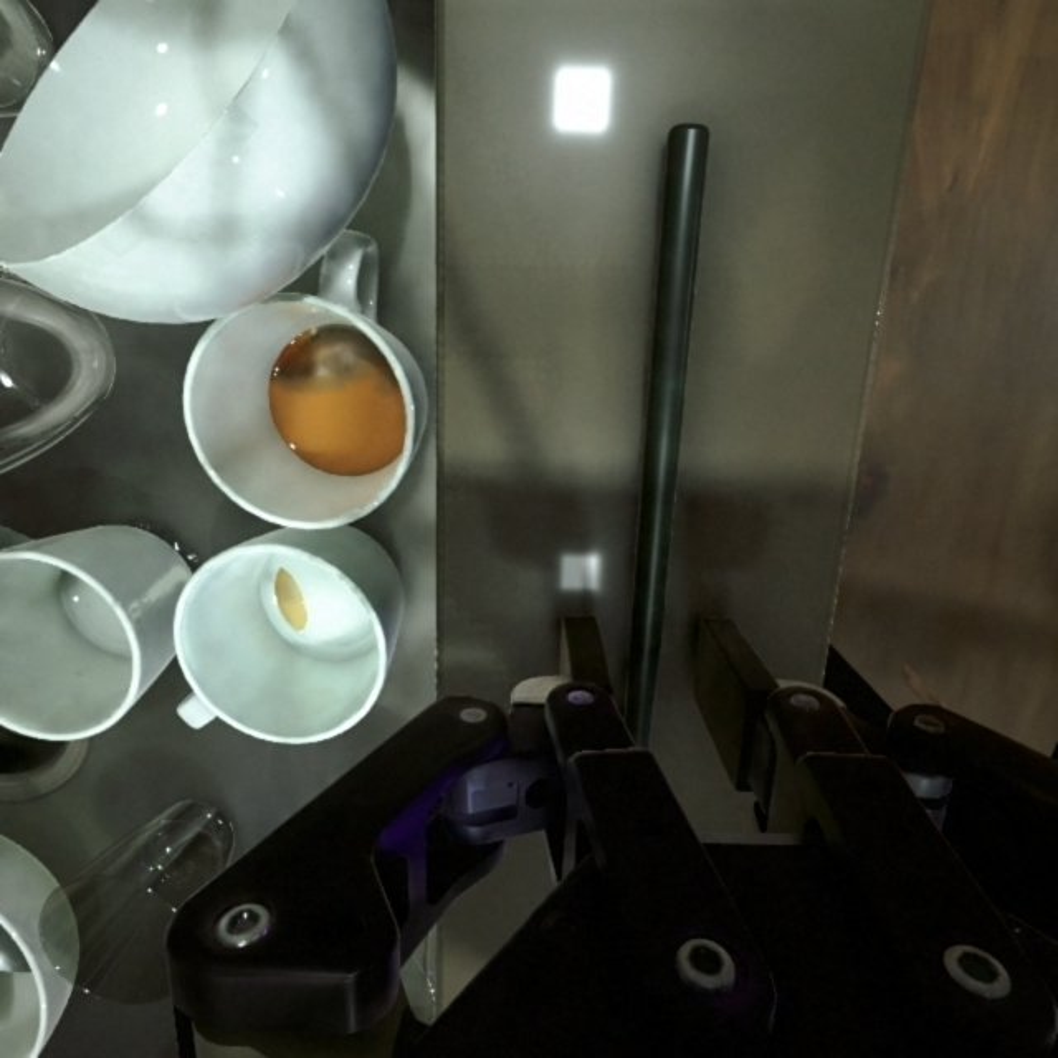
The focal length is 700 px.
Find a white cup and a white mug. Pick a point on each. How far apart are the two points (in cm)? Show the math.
White cup: pixel (257, 395), depth ≈ 31.2 cm
White mug: pixel (243, 630), depth ≈ 33.8 cm
Difference across the image ≈ 10.9 cm
Depth difference = 33.8 - 31.2 = 2.6 cm
Total distance = √(difference across the image² + depth difference²) = √(10.9² + 2.6²) = 11.2 cm
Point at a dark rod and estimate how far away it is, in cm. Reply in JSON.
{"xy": [673, 343], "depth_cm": 14.0}
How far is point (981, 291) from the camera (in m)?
1.02
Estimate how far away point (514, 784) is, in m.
0.12
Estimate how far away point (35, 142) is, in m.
0.27
